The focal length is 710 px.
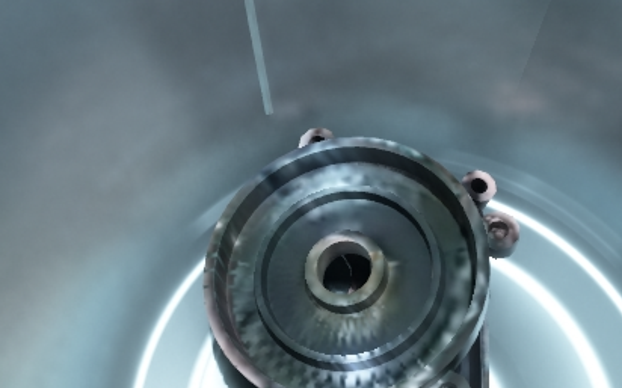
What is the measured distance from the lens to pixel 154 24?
0.133 meters

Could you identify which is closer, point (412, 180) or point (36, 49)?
point (36, 49)

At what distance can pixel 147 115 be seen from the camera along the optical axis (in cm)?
14.3

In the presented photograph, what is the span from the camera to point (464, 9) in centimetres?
14.8

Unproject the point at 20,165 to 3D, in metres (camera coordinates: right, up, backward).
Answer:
(-0.049, 0.005, -0.122)

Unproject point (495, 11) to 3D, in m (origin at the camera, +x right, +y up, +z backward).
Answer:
(0.038, 0.038, -0.147)

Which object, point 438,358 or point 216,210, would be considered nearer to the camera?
point 438,358

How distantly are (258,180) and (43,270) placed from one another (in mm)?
47

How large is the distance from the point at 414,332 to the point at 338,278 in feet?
0.113

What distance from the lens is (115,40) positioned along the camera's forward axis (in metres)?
0.129

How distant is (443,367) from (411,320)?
0.014 metres

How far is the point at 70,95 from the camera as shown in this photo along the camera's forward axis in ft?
0.415

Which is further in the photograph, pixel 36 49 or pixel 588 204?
pixel 588 204

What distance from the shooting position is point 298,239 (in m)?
0.154

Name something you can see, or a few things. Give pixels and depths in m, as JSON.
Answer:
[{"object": "black gearbox cover", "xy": [319, 203], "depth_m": 0.155}]

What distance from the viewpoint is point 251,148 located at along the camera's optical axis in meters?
0.167

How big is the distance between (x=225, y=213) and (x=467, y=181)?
0.054 meters

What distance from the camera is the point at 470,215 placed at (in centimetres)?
14.0
